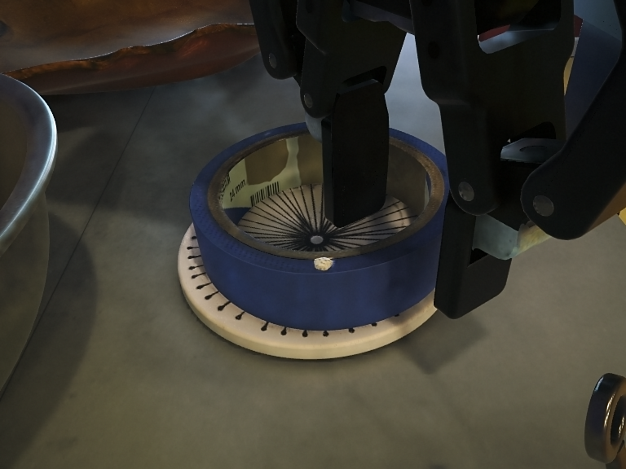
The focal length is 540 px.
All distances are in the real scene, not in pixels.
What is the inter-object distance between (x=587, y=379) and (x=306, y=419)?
0.083 meters

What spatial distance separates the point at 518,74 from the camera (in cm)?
10.6

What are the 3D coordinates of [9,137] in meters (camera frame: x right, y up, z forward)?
(-0.094, 0.030, 0.168)

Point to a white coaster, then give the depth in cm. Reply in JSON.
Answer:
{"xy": [240, 322], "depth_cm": 17.2}

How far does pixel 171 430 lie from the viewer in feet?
0.502

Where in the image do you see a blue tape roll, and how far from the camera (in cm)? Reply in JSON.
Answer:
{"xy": [325, 278], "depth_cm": 15.4}

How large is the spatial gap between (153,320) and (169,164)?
107 mm

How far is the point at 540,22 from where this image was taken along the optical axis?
112mm

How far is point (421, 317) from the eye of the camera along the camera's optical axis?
0.173m

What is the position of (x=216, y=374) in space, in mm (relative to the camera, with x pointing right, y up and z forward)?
(-30, -43, 167)

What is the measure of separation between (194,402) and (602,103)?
0.131 m

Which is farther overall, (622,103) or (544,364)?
(544,364)

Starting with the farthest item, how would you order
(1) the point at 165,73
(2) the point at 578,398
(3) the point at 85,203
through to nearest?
(1) the point at 165,73 > (3) the point at 85,203 > (2) the point at 578,398

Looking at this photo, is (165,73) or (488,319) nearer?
(488,319)

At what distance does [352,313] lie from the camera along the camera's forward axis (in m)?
0.164

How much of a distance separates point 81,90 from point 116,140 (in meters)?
0.061

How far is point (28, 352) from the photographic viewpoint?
0.178 metres

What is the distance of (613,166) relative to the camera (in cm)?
8.4

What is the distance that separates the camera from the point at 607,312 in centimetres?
17.9
